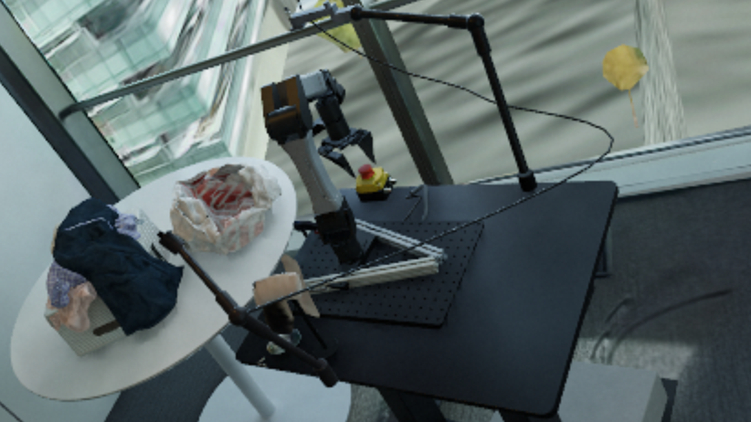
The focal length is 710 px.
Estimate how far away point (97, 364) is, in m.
1.900
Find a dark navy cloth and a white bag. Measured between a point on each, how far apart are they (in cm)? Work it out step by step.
Dark navy cloth: at (136, 300), depth ≈ 183.6 cm
White bag: at (200, 218), depth ≈ 202.1 cm
Offset across the image ≈ 25.8 cm
Depth offset = 202.1 - 183.6 = 18.5 cm
Straight-line distance = √(offset across the image² + depth offset²) = √(25.8² + 18.5²) = 31.7 cm
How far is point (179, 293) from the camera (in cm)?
197.5
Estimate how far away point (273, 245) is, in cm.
194.1
